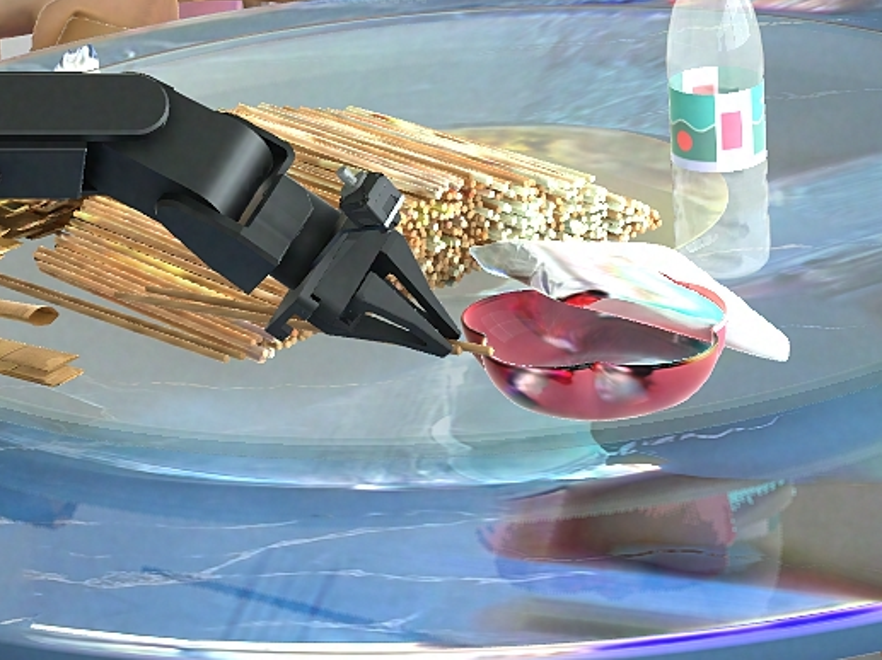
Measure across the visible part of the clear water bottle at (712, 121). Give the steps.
Physical span: about 6.4 cm
Opposite edges: (670, 123), (763, 119)
Span in pixels = sqrt((763 - 670)^2 + (123 - 119)^2) = 93 px
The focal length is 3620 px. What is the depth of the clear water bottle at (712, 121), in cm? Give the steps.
Distance = focal length * physical span / span in pixels = 3620 * 6.4 / 93 = 249.1 cm
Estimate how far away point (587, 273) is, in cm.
233.2
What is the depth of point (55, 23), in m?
3.611
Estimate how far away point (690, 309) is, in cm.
232.1
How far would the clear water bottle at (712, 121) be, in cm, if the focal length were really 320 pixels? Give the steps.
Distance = focal length * physical span / span in pixels = 320 * 6.4 / 93 = 22.0 cm
